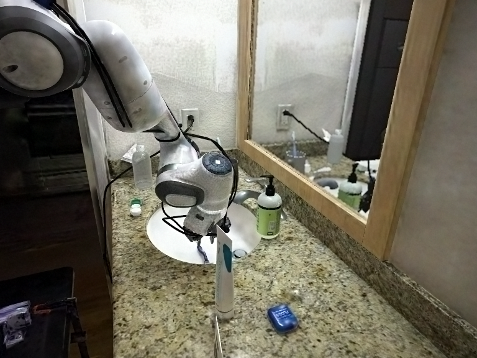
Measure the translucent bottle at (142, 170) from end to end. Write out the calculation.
Actual size ≈ 14.3 cm
Opposite edges: (140, 151), (144, 188)
Size in the image = √((144 − 140)² + (188 − 151)²) = 37 px
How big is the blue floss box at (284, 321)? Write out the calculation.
Actual size ≈ 5.3 cm
Opposite edges: (276, 306), (290, 330)
Size in the image = √((290 − 276)² + (330 − 306)²) = 28 px
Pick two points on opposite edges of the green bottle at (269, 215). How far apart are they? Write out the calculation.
Actual size ≈ 6.6 cm
Opposite edges: (256, 214), (280, 216)
Size in the image = √((280 − 256)² + (216 − 214)²) = 24 px
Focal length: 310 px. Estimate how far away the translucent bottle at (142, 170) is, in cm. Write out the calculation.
Distance = focal length × actual size / size in the image = 310 × 14.3 / 37 = 119.8 cm
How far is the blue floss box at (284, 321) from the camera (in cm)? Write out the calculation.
Distance = focal length × actual size / size in the image = 310 × 5.3 / 28 = 58.7 cm
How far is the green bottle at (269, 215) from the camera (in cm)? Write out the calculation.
Distance = focal length × actual size / size in the image = 310 × 6.6 / 24 = 85.2 cm
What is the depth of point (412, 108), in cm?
54.5
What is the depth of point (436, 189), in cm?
54.2
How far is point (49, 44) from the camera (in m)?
0.361
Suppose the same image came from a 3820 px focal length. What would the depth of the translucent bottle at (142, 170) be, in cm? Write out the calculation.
Distance = focal length × actual size / size in the image = 3820 × 14.3 / 37 = 1476.4 cm
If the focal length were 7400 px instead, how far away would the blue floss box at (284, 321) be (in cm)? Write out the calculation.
Distance = focal length × actual size / size in the image = 7400 × 5.3 / 28 = 1400.7 cm
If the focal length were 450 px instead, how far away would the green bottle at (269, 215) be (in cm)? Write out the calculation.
Distance = focal length × actual size / size in the image = 450 × 6.6 / 24 = 123.8 cm
